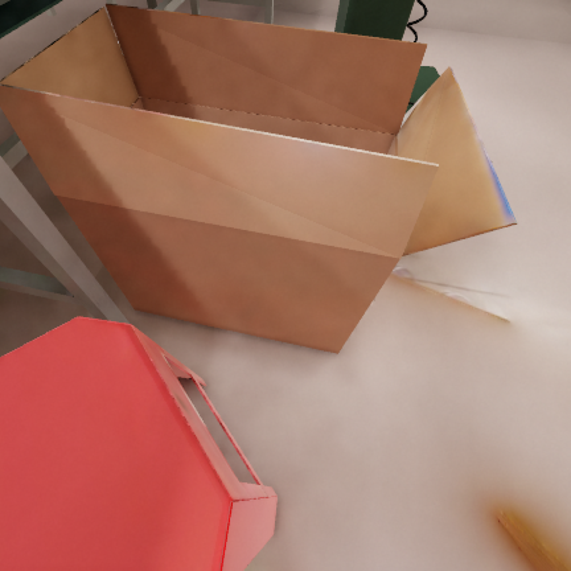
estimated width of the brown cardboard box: 72.0 cm
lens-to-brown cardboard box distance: 37.7 cm
